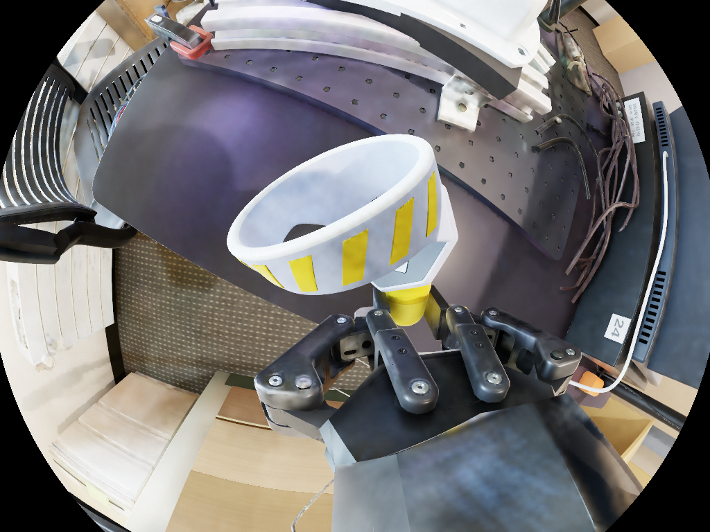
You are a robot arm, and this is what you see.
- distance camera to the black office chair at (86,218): 10.4 inches.
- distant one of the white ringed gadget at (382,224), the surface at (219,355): The surface at (219,355).
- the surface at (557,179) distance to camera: 8.1 inches.
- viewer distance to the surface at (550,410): 1.2 inches.
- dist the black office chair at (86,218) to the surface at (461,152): 23.2 inches.
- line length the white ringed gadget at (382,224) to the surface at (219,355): 41.8 inches.
